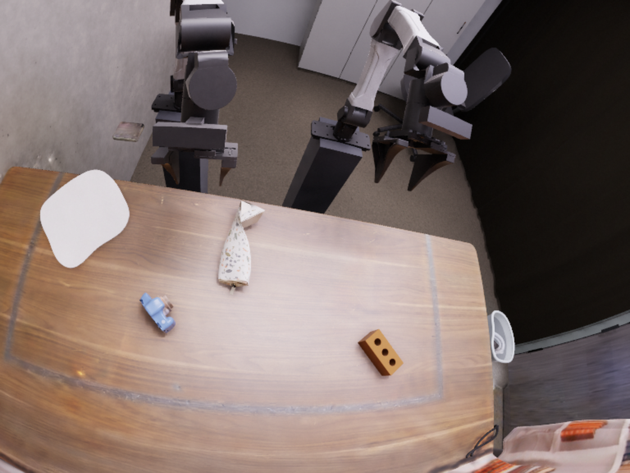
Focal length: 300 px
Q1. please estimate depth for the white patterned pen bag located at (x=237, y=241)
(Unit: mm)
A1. ~607 mm.

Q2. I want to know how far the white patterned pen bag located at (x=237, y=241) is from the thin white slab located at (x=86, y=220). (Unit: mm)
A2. ~375 mm.

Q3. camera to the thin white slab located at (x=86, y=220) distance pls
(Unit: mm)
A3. ~544 mm.

